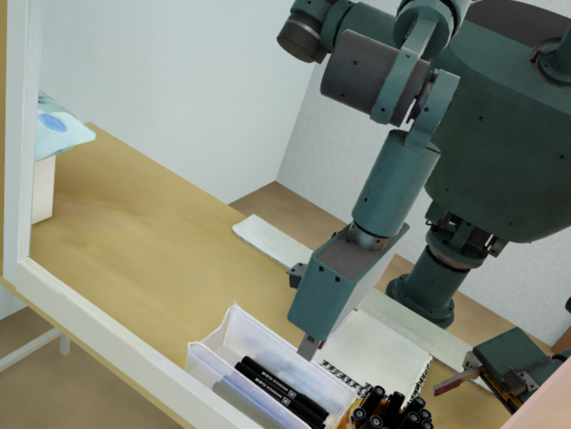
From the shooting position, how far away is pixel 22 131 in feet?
1.91

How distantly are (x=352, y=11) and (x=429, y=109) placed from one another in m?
0.49

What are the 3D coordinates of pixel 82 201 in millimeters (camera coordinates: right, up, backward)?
(-370, 23, -920)

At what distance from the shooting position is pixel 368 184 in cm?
44.9

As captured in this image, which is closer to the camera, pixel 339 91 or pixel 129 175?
pixel 339 91

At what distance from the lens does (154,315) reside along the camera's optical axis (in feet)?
2.43

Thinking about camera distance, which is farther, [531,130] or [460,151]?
[460,151]

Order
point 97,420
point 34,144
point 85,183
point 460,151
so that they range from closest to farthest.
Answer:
point 34,144 → point 460,151 → point 85,183 → point 97,420

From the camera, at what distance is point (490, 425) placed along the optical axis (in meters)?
0.77

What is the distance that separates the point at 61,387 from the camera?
142.0cm

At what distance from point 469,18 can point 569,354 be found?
1.561ft

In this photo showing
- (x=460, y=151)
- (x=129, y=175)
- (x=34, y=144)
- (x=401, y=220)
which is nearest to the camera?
(x=401, y=220)

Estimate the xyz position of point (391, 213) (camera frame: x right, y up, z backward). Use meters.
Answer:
(0.091, 0.000, -0.443)

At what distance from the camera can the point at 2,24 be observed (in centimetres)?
57.1

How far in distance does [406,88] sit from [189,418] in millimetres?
453

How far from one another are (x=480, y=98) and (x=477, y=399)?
18.32 inches

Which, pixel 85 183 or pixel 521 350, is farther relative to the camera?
pixel 85 183

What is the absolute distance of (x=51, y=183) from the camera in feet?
2.69

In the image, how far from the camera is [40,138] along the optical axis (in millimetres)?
683

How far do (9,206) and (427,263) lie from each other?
30.32 inches

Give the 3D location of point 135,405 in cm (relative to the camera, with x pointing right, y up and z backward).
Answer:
(-44.0, -56.0, -144.8)

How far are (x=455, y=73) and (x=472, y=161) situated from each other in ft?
0.49

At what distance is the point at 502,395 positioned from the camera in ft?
2.19
